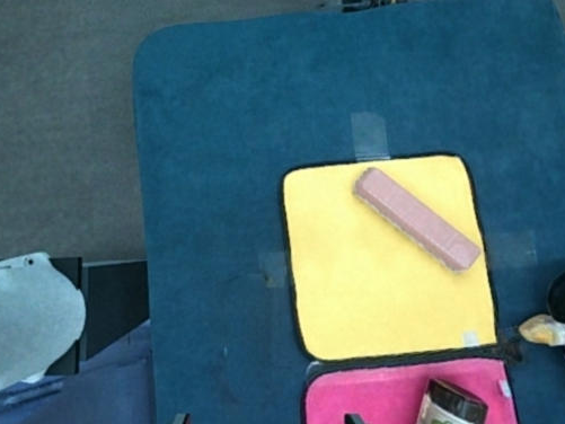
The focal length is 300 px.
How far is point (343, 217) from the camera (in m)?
0.450
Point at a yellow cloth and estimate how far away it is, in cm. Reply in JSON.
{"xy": [342, 319], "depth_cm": 43.4}
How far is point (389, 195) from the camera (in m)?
0.426
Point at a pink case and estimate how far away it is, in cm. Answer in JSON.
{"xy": [447, 249], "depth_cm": 41.6}
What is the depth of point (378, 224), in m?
0.448
